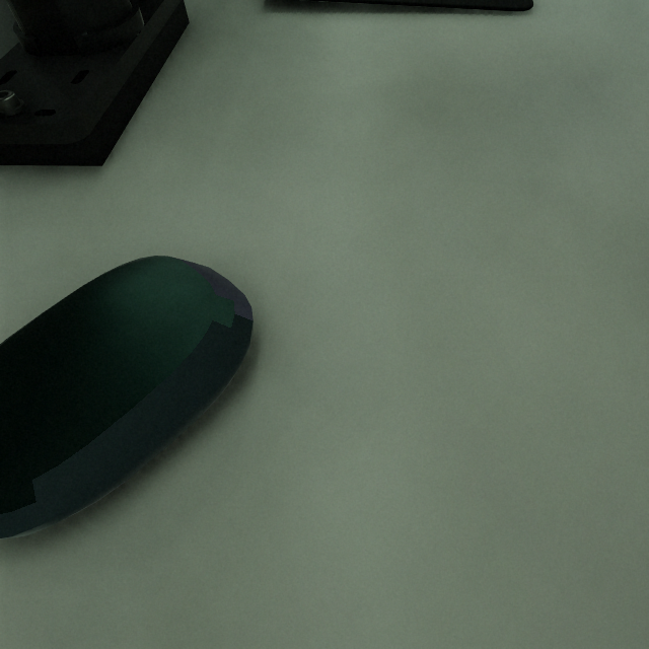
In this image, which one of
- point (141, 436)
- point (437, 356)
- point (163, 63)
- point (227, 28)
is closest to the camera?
point (141, 436)

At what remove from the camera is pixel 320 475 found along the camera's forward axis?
0.132m

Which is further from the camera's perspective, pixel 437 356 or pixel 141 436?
pixel 437 356

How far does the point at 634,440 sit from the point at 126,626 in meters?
0.151

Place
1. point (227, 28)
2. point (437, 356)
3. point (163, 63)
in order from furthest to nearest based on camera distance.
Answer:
point (227, 28)
point (163, 63)
point (437, 356)

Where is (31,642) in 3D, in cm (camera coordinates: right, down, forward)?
(-7.3, 8.0, 11.1)

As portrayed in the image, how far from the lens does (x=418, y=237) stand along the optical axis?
18.9 centimetres

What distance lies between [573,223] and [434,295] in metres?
0.075

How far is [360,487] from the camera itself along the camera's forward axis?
0.130 m

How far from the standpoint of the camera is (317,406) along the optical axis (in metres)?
0.145

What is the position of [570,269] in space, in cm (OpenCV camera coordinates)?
(9.7, -2.2, 17.5)

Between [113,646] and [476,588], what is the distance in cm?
9.2

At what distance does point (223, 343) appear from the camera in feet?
0.444

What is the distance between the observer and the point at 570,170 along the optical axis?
8.30 inches

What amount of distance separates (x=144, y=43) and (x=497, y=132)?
21.1cm

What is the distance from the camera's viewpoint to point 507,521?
12.2 cm

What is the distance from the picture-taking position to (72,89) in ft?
0.725

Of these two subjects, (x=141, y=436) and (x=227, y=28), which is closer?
(x=141, y=436)

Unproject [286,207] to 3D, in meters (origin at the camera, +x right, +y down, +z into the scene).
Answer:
(-0.018, -0.054, 0.205)

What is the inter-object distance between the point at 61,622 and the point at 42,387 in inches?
2.36

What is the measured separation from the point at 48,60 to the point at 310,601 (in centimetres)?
29.1

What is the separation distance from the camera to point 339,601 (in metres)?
0.113

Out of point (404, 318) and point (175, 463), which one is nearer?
point (175, 463)
